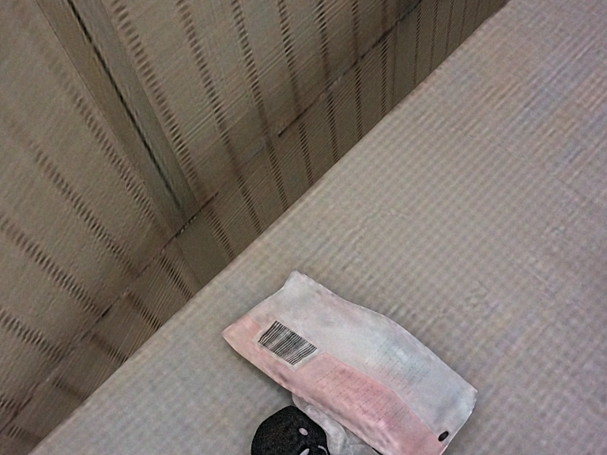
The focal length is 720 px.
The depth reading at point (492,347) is 64.4 centimeters.
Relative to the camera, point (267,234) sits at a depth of 71.3 centimeters.
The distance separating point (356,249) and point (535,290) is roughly 17.1 centimeters.
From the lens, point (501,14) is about 80.3 centimeters away.
